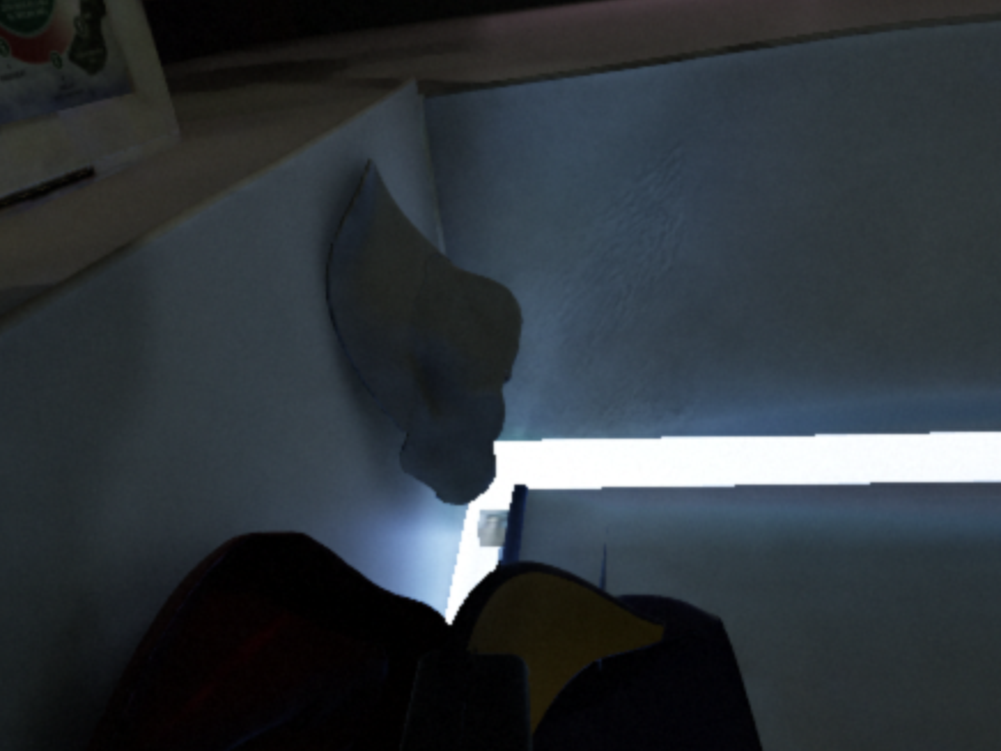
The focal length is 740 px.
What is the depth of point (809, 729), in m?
0.516
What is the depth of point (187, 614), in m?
0.242
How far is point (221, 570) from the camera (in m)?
0.260
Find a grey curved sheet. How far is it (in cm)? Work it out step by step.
Location: (425, 373)
Endpoints: (360, 182), (495, 457)
Size in the image = sqrt((495 - 360)^2 + (457 - 182)^2) = 306 px
Physical size: about 19.0 cm
Depth = focal length * physical size / size in the image = 740 * 19.0 / 306 = 45.9 cm
